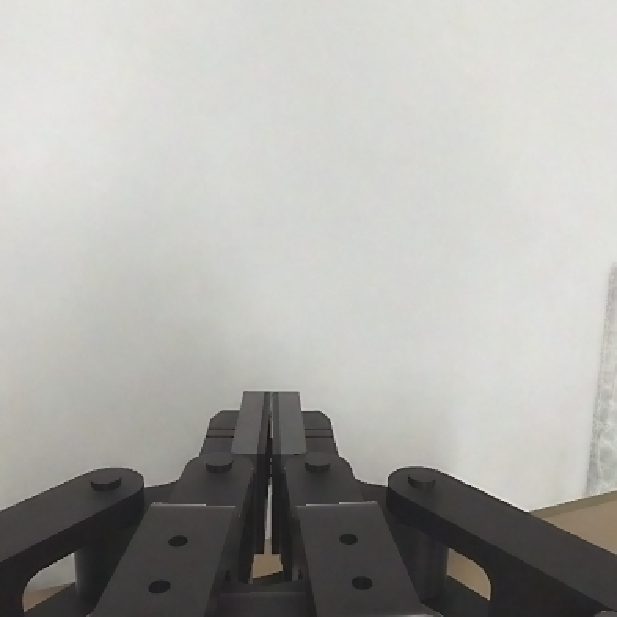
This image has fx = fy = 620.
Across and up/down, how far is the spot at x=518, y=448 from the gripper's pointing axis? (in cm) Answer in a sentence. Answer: It's 12.3 centimeters to the right and 7.9 centimeters down in the gripper's frame.
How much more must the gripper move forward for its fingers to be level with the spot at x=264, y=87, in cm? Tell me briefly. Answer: Roughly 13.4 centimeters ahead of the tips.
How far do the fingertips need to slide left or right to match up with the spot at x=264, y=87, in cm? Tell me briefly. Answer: 0.3 centimeters to the left, roughly.
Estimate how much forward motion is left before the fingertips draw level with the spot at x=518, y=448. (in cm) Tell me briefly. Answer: Around 14.9 centimeters forward.
